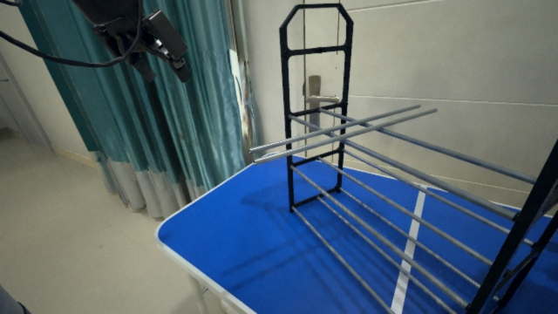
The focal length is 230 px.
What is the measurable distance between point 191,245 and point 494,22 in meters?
0.963

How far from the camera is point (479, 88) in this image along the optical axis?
2.148 ft

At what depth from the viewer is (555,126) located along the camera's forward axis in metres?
0.609

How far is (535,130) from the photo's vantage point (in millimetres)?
632

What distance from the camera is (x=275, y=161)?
93.1cm

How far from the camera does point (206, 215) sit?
66.0cm

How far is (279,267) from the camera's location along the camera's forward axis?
0.489m

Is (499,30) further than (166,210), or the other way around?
(166,210)

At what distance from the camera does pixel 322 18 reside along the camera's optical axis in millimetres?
784

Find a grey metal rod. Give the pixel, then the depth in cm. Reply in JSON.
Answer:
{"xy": [364, 130], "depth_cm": 37.9}

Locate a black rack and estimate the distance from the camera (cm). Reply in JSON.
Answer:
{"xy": [545, 187], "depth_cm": 17.3}

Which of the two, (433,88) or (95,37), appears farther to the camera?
(95,37)

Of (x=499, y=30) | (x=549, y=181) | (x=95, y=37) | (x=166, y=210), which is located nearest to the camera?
(x=549, y=181)

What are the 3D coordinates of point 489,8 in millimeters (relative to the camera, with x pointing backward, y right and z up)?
(-579, 541, 382)

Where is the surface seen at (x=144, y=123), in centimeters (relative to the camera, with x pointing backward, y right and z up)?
(-134.0, -80.0, 19.9)

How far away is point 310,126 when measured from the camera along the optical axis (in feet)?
1.449

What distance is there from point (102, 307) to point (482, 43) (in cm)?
192.4

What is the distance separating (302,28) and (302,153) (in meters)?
0.515

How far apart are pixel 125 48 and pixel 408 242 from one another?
0.676 meters
